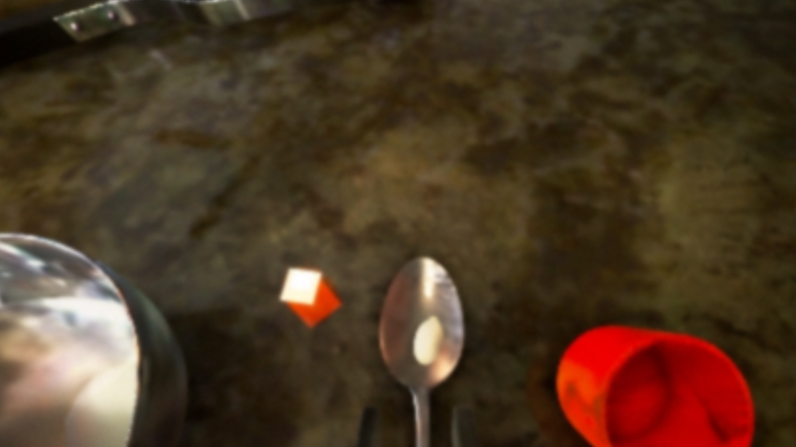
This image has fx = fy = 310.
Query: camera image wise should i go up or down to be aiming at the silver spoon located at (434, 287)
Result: up
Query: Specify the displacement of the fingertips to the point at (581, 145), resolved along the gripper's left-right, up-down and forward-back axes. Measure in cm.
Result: right by 9.8, up by 10.0, forward by 11.2
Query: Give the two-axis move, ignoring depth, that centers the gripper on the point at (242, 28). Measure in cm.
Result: left by 13.1, up by 18.1
